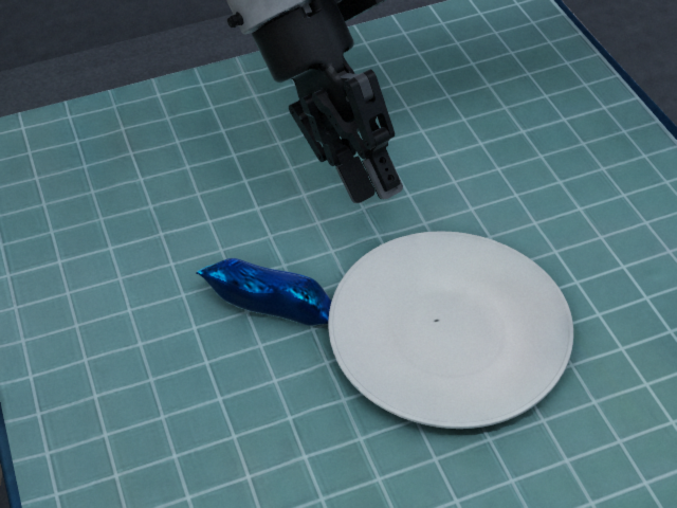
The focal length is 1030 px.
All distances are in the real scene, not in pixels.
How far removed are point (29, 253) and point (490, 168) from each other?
17.55 inches

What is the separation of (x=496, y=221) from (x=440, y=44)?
0.878ft

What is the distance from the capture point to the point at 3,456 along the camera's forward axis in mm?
818

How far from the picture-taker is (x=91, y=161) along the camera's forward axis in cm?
103.1

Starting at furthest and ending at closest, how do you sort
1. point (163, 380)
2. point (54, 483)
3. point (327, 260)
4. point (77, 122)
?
point (77, 122)
point (327, 260)
point (163, 380)
point (54, 483)

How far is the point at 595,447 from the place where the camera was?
0.811 metres

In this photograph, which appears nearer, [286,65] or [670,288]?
[286,65]

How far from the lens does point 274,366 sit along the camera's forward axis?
34.14 inches

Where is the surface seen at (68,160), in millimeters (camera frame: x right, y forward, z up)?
(-270, 1033, 94)

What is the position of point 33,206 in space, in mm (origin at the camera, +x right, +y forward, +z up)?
(-292, 989, 45)

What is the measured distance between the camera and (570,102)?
107.7 cm

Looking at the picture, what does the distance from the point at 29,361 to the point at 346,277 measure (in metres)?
0.279

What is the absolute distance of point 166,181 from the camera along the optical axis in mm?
1011

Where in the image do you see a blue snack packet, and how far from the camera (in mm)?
(299, 297), 871 mm

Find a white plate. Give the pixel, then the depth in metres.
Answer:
[431,313], 0.898 metres

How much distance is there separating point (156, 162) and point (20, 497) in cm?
37.1

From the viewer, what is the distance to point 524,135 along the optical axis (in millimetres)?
1044

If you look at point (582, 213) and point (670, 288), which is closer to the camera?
point (670, 288)

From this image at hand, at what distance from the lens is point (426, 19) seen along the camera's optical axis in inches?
46.16
